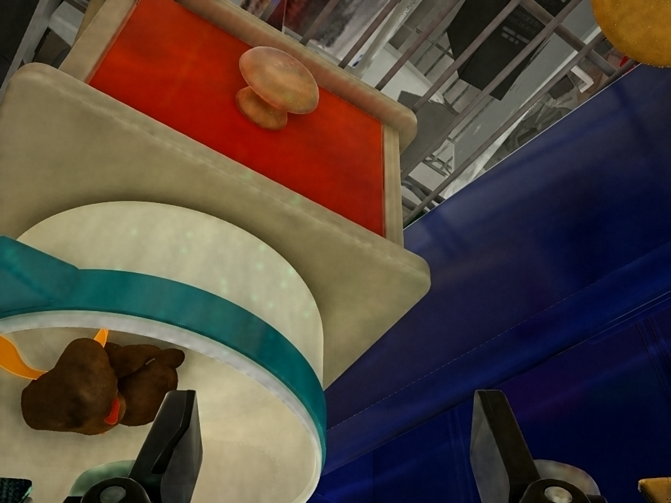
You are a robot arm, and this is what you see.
The Euclidean distance from the brown toy at <134, 382> to the surface at <522, 33> measures 66 centimeters.
Of the surface at <465, 428> and the brown toy at <134, 382>, the one nearer the lens is the brown toy at <134, 382>.
The distance between the camera and the surface at <522, 33> comes out to 78 centimeters.
The depth at the surface at <575, 498> is 13 centimeters.
From the camera, the surface at <539, 27> is more distant than the surface at <619, 78> by 47 centimeters.
